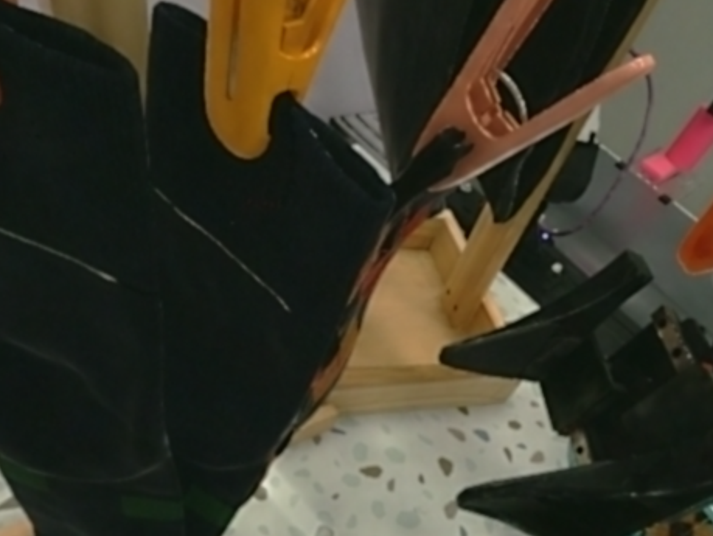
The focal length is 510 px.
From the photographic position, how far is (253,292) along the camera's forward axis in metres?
0.152

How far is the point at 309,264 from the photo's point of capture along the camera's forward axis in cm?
13.3

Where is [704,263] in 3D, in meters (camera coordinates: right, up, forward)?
(0.103, -0.001, 0.142)

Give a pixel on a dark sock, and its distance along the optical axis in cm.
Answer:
(16, 325), 14.2 cm

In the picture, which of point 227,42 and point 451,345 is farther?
point 451,345

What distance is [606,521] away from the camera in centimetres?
21.8

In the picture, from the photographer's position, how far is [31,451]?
0.163 m

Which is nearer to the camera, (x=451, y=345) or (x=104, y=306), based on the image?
(x=104, y=306)

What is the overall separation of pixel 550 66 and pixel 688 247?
0.208 metres

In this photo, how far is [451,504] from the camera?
0.385 m

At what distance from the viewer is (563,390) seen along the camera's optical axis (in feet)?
0.962

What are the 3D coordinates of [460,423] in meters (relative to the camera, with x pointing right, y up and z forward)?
(0.103, -0.154, 0.454)

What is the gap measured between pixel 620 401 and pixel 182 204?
0.245m

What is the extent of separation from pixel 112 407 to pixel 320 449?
0.276 m

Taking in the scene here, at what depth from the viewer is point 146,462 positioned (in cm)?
15.5

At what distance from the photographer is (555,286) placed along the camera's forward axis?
64.7 centimetres

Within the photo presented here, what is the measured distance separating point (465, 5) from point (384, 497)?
1.052 ft

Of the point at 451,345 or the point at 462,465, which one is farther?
the point at 462,465
